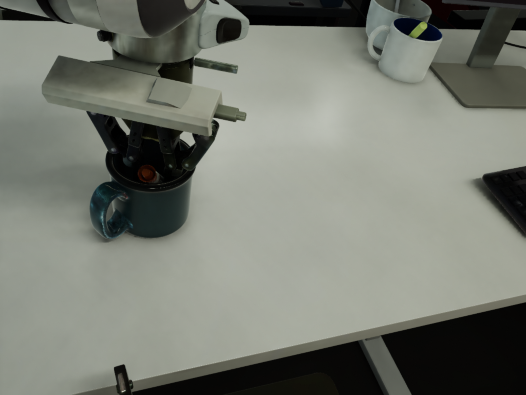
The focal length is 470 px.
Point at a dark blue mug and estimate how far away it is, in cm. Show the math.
Pixel: (163, 214)
Edge pixels: (93, 192), (189, 209)
Size in pixels = √((189 − 93)² + (209 − 192)²) = 97 px
Actual size ≈ 11.9 cm
Depth = focal length × actual size ÷ size in pixels = 470 × 11.9 ÷ 97 = 57.7 cm
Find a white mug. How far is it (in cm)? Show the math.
Pixel: (398, 56)
Edge pixels: (372, 31), (431, 61)
Size in pixels = √((431 − 372)² + (61 − 31)²) = 66 px
Actual size ≈ 13.5 cm
Depth = focal length × actual size ÷ size in pixels = 470 × 13.5 ÷ 66 = 96.1 cm
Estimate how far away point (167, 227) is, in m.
0.576
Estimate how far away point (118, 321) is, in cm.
49.8
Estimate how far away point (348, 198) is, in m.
0.697
